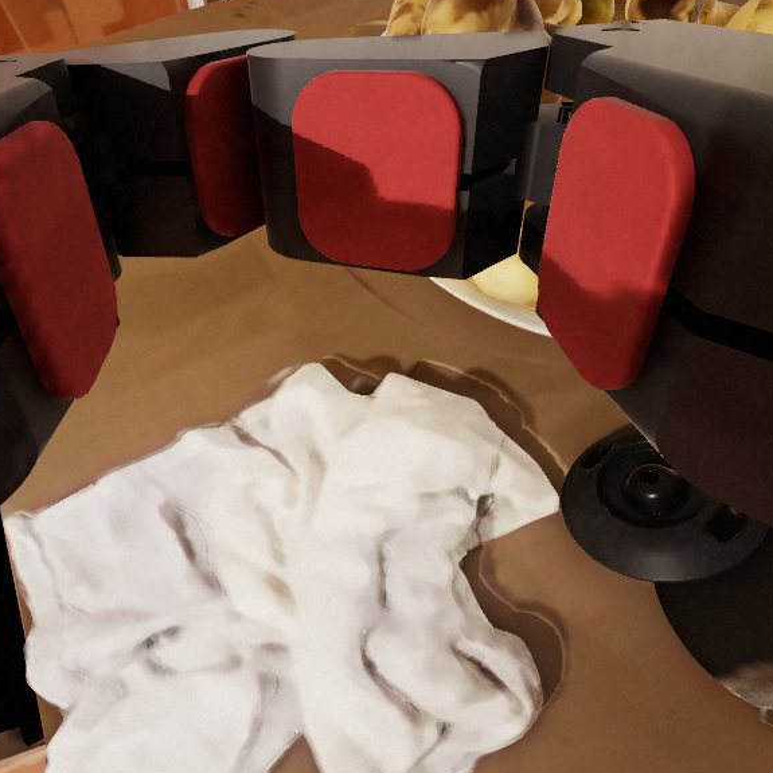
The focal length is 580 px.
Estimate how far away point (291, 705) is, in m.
0.26
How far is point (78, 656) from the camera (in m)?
0.26
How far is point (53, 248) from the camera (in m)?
0.07
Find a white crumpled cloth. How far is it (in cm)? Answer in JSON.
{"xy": [205, 594], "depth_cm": 27.2}
